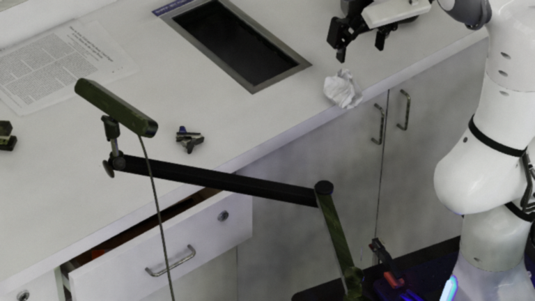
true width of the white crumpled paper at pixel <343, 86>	0.2 ft
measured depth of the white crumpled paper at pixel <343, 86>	8.3 ft
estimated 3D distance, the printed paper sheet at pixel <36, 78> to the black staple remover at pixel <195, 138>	1.4 ft
